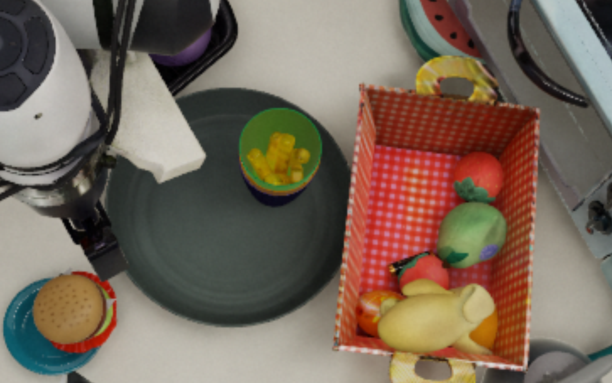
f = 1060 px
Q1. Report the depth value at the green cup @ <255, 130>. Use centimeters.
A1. ~102 cm.

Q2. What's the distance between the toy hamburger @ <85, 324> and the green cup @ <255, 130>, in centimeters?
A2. ~24 cm.

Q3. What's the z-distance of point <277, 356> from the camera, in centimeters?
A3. ~105 cm.

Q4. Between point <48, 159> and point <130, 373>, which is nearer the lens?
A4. Point <48, 159>.

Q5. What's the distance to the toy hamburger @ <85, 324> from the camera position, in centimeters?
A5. ~98 cm.

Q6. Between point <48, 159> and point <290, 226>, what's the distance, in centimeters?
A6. ~44 cm.

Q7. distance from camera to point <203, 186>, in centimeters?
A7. ~110 cm.

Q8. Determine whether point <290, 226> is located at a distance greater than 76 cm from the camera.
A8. Yes.

